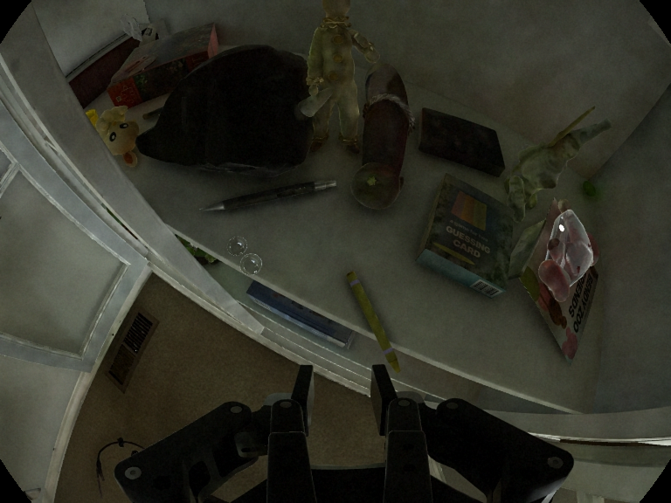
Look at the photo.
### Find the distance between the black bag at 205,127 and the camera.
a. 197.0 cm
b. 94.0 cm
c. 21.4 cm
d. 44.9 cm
c.

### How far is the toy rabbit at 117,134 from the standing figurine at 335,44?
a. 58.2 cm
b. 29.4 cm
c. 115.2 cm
b.

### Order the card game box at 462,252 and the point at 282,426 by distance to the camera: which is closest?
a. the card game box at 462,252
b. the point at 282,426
b.

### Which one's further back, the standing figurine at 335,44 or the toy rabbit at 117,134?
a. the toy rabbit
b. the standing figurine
a.

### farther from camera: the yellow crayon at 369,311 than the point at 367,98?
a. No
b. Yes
a.

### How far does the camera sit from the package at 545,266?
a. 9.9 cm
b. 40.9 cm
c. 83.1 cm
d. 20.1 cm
d.

